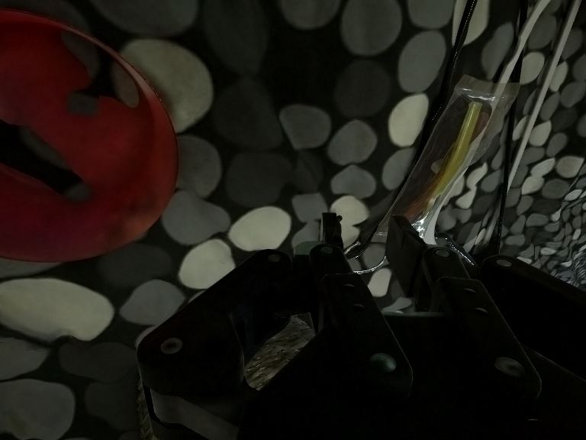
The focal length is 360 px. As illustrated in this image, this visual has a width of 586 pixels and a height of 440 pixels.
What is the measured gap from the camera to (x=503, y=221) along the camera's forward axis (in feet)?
1.56

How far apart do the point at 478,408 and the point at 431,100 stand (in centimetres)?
27.3

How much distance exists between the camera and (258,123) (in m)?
0.24

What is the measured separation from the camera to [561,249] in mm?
540

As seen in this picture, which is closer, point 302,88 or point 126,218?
point 126,218

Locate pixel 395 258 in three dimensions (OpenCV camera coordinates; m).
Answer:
(0.045, 0.017, 0.160)

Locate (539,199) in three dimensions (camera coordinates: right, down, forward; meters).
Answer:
(0.314, -0.026, 0.464)

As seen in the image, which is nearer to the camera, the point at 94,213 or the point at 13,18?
the point at 13,18

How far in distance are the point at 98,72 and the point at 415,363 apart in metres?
0.20

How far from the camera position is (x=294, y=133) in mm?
280

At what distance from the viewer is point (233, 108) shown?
0.23m

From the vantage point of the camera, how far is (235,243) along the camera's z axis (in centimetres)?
31.4

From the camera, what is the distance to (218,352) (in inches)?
3.44

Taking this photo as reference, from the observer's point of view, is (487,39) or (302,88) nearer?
(302,88)

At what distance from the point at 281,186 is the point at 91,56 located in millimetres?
156

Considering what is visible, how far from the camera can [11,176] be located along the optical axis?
0.20 metres

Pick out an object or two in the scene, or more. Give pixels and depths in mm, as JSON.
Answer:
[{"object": "clear plastic packet", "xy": [453, 139], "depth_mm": 284}, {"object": "white clothes hanger", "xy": [554, 56], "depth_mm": 332}, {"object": "red bowl", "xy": [126, 143], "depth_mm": 217}]

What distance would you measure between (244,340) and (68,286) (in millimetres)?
207
